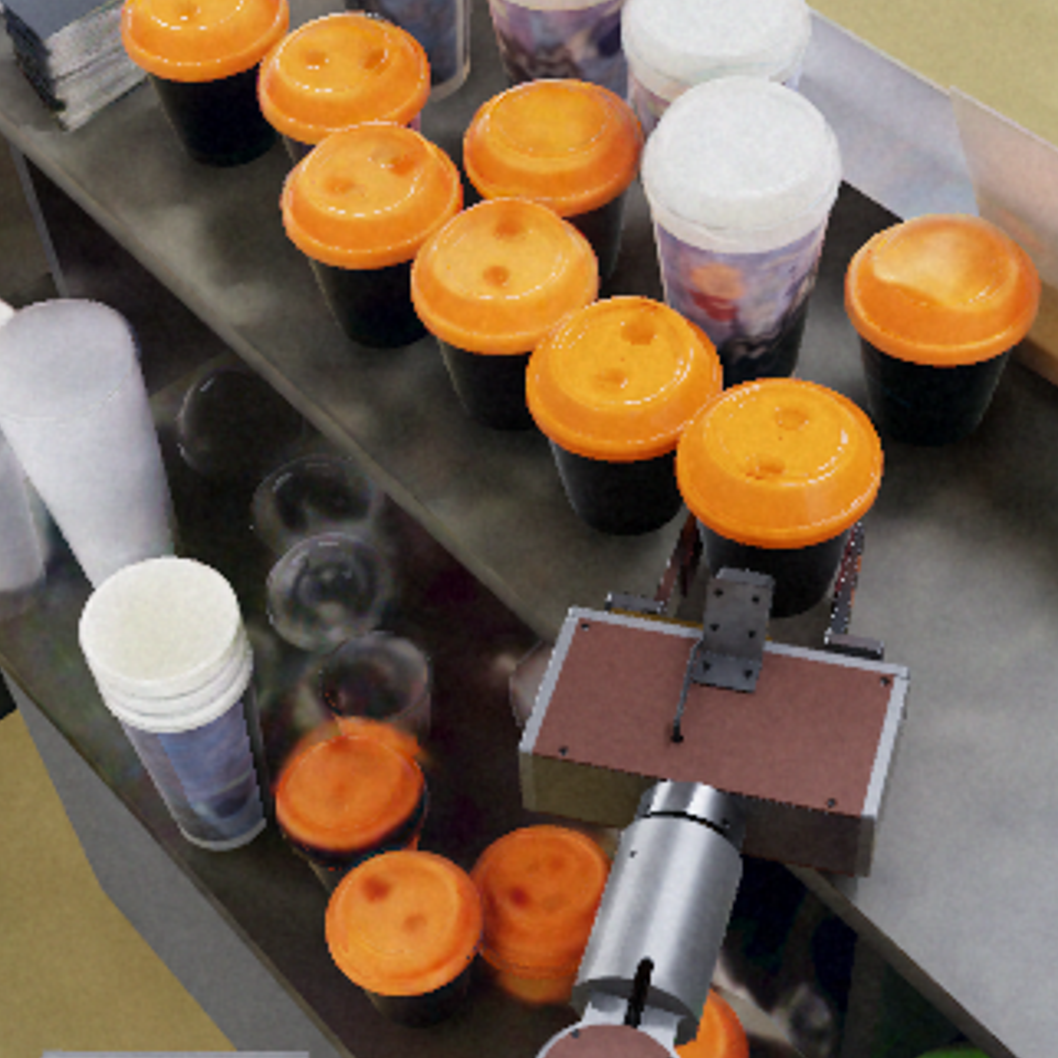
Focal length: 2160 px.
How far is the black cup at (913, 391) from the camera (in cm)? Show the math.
Real span ≈ 6.1 cm
Opposite edges: (864, 386), (991, 400)
Span in pixels = √((991 - 864)² + (400 - 386)²) = 128 px
Depth = focal length · real span / span in pixels = 2160 · 6.1 / 128 = 102.9 cm
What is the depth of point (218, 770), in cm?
127.4
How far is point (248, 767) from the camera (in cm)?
129.6
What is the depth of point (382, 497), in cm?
149.0
